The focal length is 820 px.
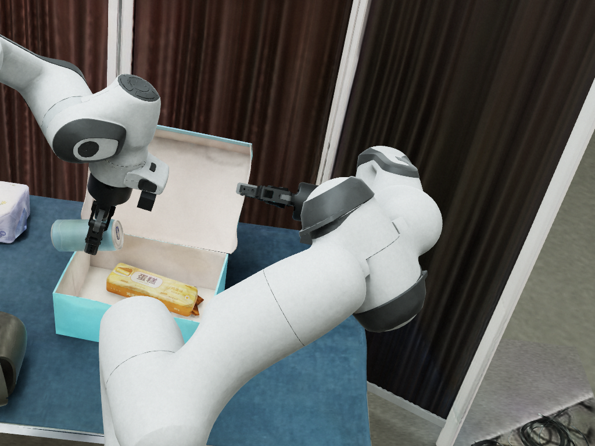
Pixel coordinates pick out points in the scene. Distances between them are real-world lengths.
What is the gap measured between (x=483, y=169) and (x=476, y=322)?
0.444 metres

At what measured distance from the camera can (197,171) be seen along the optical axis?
63.94 inches

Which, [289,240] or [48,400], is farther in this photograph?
[289,240]

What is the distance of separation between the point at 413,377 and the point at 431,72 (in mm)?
911

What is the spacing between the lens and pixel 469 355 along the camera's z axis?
85.26 inches

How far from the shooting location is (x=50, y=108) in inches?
48.30

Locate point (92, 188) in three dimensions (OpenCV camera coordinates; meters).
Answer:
(-0.343, -0.058, 1.363)

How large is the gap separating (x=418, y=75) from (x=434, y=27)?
11.9 cm

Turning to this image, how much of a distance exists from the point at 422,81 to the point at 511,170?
284 millimetres

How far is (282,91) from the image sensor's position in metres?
1.916

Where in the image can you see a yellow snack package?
[185,301]

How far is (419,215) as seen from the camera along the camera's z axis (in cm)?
112.3

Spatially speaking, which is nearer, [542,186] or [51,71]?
[51,71]

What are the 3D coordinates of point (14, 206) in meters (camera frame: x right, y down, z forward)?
(-0.579, -0.034, 1.665)

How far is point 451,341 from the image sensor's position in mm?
2170

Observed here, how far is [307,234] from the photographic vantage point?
1535mm

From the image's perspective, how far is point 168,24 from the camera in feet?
5.690

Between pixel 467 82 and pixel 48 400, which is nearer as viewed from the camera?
pixel 48 400
